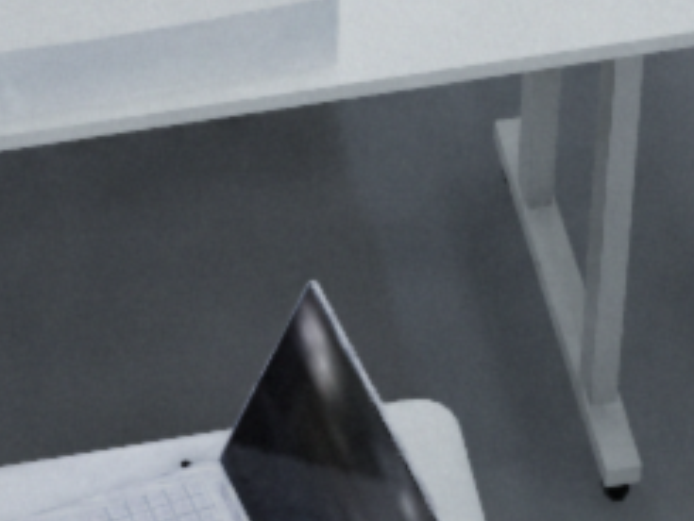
The distance from the camera to the surface at (x=32, y=400) comes out to 515 centimetres.
The distance from the camera to the surface at (x=293, y=355) comes out to 410 centimetres.
Straight-line distance, the surface at (x=584, y=479) to the surface at (x=145, y=327): 53 centimetres.
In the comparison between the surface at (x=247, y=457) and the surface at (x=145, y=327), the closer to the camera is the surface at (x=247, y=457).
